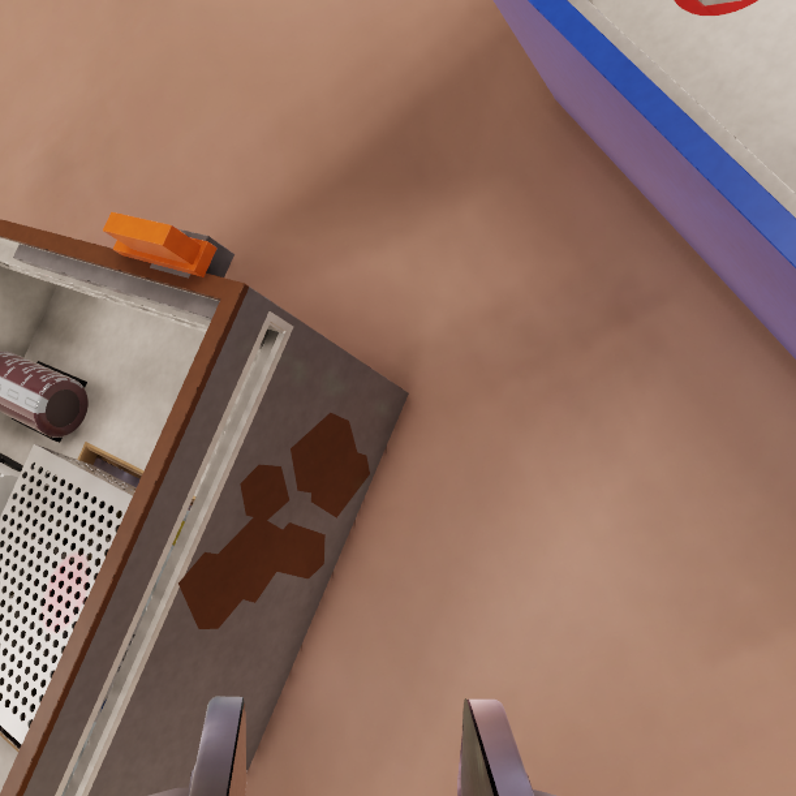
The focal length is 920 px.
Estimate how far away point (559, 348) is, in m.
0.387
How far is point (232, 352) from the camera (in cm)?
33.0
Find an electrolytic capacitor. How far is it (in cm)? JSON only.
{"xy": [51, 411], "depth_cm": 44.9}
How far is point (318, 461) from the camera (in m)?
0.384
